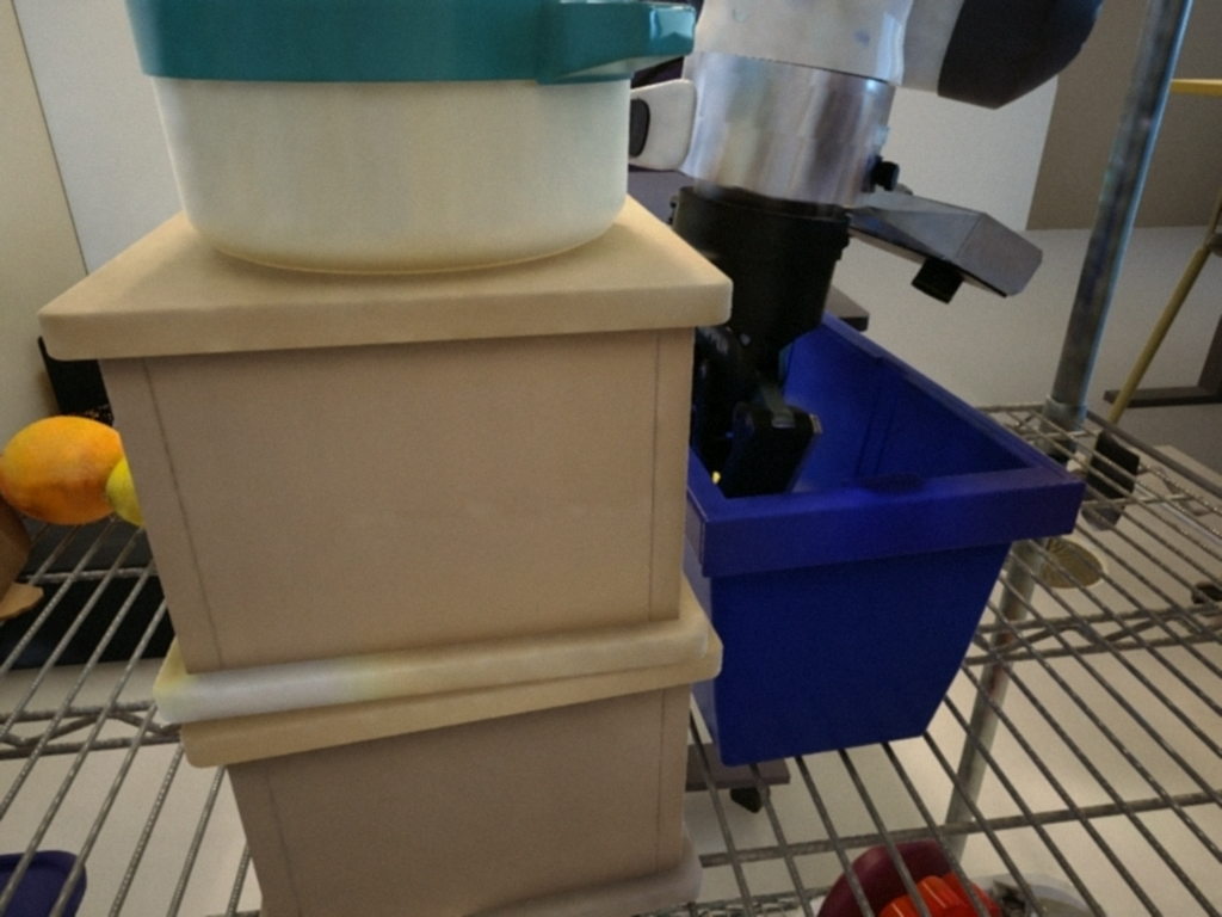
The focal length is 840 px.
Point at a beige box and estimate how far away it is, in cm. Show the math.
Pixel: (394, 442)
Edges: (130, 472), (690, 405)
Size in the image = √((690 - 130)² + (472 - 405)²) = 564 px
Real size ≈ 13.5 cm
Distance from the camera = focal length × real size / size in the image = 840 × 13.5 / 564 = 20.1 cm
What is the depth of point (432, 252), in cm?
19.2
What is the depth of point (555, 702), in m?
0.240
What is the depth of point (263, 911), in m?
0.282
